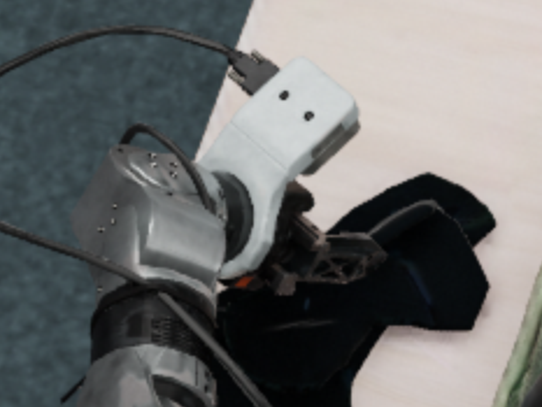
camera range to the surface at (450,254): 2.8 m.
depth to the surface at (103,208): 2.6 m.
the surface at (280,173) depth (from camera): 2.7 m.
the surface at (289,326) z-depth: 2.8 m.
